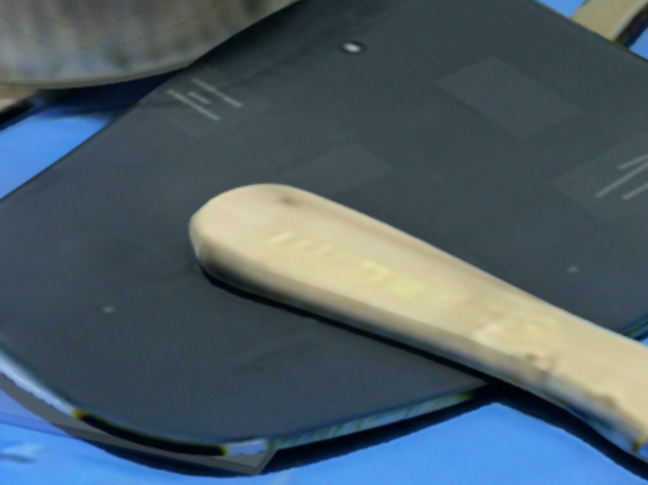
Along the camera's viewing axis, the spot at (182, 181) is 576 mm out.
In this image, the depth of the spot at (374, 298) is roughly 531 mm.
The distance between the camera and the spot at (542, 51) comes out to 597 mm.
